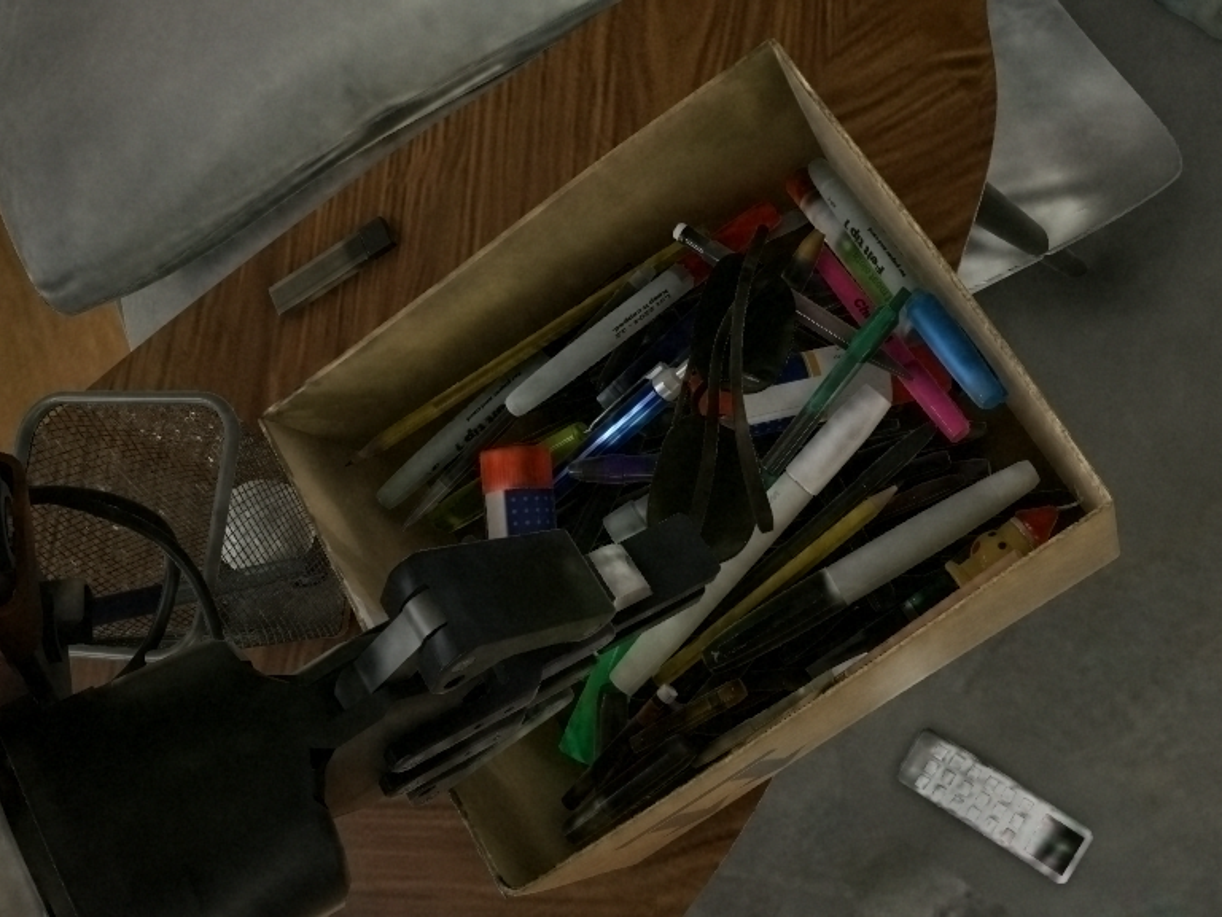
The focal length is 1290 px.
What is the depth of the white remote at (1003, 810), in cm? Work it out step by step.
Real span ≈ 14.1 cm
Endpoints: (909, 749), (1080, 860)
Span in pixels = √((1080 − 909)² + (860 − 749)²) = 204 px
Distance from the camera = focal length × real span / span in pixels = 1290 × 14.1 / 204 = 89.2 cm
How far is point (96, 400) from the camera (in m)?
0.489
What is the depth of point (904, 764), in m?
0.948
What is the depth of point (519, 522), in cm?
48.1
